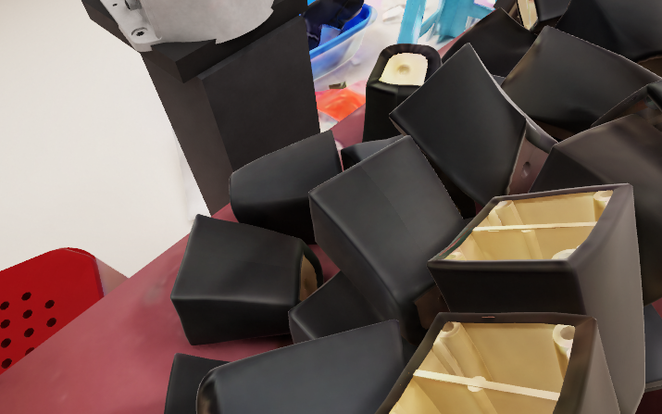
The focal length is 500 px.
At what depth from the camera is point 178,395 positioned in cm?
22.8

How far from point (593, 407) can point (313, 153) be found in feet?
0.726

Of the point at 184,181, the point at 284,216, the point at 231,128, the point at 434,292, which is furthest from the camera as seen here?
the point at 184,181

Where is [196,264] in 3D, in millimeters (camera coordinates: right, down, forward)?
(-74, 31, 274)

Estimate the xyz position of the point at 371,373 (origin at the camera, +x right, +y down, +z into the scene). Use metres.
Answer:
(0.014, 0.060, 0.183)

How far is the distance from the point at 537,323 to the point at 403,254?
6.6cm

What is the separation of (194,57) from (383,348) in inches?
14.74

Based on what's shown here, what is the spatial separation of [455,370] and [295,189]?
16.3 centimetres

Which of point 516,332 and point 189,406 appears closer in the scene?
point 516,332

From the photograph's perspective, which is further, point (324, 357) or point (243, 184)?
point (243, 184)

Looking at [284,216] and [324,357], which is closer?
[324,357]

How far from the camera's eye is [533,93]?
0.976 feet

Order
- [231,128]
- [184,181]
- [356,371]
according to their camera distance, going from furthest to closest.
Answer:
[184,181] → [231,128] → [356,371]

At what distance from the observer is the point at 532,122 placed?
0.249 meters

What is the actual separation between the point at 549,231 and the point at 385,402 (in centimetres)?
8.2

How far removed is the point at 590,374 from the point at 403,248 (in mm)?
90

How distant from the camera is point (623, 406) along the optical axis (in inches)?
6.91

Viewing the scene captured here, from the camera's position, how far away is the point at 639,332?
18.6 centimetres

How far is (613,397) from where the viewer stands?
152 mm

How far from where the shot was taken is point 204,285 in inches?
10.54

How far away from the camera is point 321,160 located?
1.035 feet

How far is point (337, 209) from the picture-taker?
0.720 ft

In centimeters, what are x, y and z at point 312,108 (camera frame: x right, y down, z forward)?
(-2.4, -12.6, 62.6)
